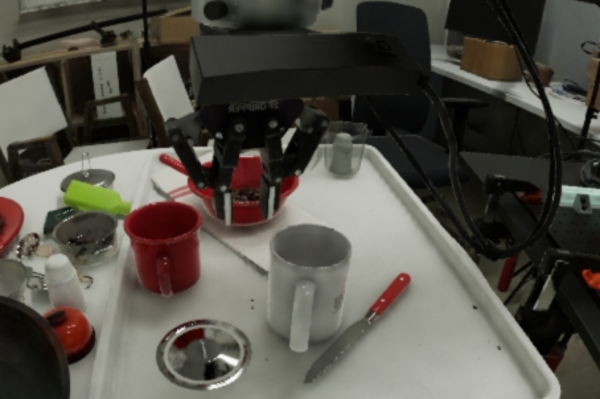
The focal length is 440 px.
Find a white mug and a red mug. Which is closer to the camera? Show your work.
White mug: at (303, 275), depth ≈ 39.9 cm
Red mug: at (159, 238), depth ≈ 55.4 cm
Compare the depths: 39.9 < 55.4
Closer: white mug
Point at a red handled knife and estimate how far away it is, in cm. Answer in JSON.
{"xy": [335, 348], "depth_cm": 43.6}
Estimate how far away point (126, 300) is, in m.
0.49
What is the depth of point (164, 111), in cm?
159.0
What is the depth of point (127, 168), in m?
0.83
